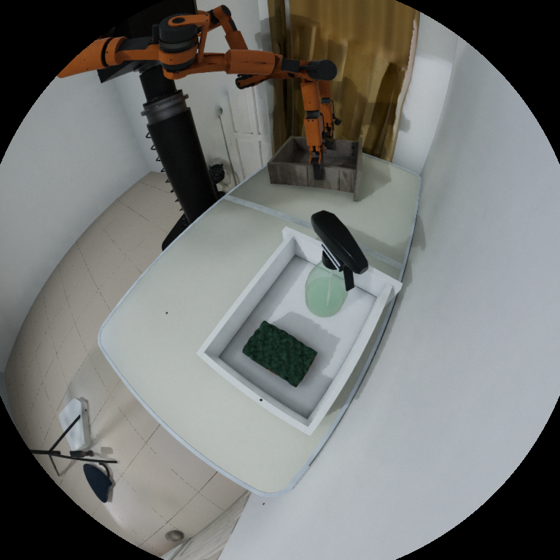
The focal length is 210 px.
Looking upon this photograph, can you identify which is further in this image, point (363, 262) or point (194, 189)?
point (194, 189)

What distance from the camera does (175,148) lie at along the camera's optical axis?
0.516 m

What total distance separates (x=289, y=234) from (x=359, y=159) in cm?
39.7

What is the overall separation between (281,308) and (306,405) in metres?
0.191

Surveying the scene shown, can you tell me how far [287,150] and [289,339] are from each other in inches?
28.41

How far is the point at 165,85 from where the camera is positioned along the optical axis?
0.352 m

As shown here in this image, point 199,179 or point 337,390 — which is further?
point 199,179

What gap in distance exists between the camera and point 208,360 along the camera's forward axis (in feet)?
1.002

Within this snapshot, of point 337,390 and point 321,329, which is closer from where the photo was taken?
point 337,390

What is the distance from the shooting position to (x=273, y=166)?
0.611 meters

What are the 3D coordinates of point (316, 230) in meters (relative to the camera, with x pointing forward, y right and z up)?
(0.245, 0.045, 0.060)

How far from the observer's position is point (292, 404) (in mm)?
318

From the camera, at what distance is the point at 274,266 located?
39.6cm

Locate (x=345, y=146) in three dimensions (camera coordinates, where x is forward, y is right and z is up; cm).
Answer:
(69.9, 26.5, 53.9)

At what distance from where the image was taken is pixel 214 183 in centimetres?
152.6

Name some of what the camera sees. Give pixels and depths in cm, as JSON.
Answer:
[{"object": "green spray bottle", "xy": [325, 282], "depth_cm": 29.1}]

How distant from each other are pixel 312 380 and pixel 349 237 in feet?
0.829

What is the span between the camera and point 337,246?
218 millimetres
